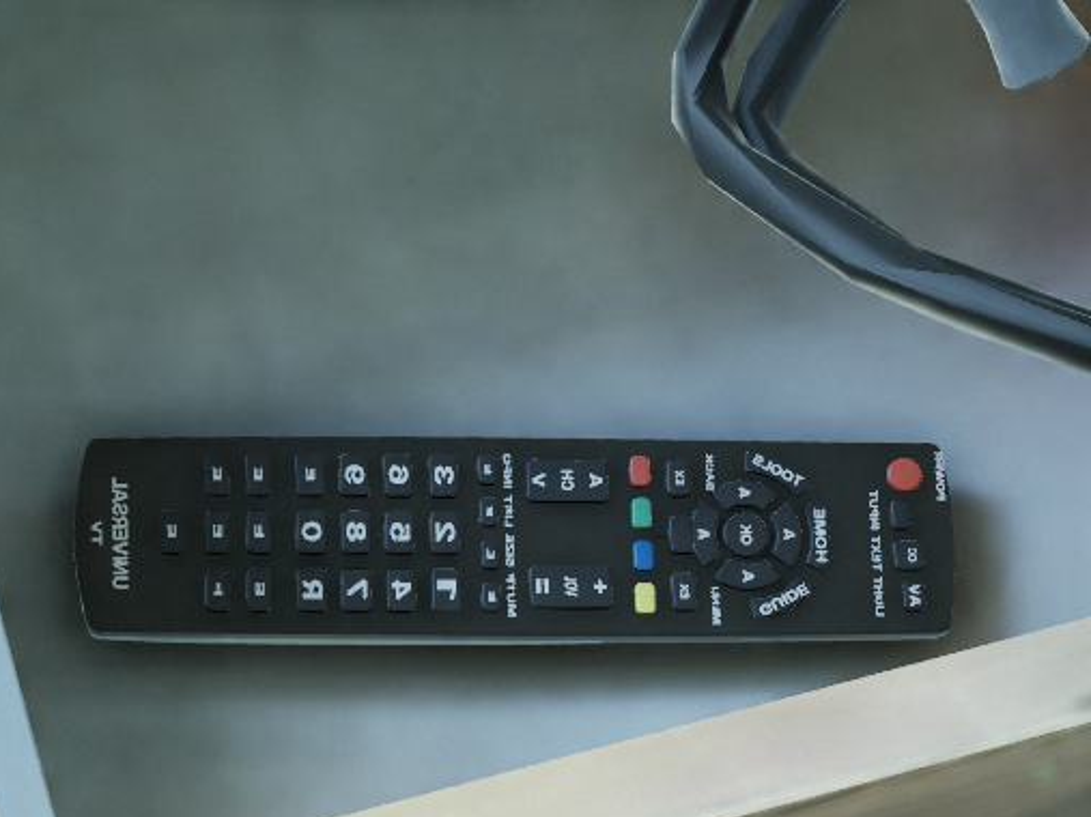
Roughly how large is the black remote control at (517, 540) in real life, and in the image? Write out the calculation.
True size ~ 20.9 cm
Endpoints: (73, 540), (952, 540)
Apparent size = 952 - 73 = 879 px
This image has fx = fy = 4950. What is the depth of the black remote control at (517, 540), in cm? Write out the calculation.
Distance = focal length * true size / apparent size = 4950 * 20.9 / 879 = 117.7 cm
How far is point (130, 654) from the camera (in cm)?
118.4
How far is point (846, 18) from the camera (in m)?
1.238
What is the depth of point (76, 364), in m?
1.204
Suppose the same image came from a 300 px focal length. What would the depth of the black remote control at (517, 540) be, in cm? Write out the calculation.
Distance = focal length * true size / apparent size = 300 * 20.9 / 879 = 7.1 cm
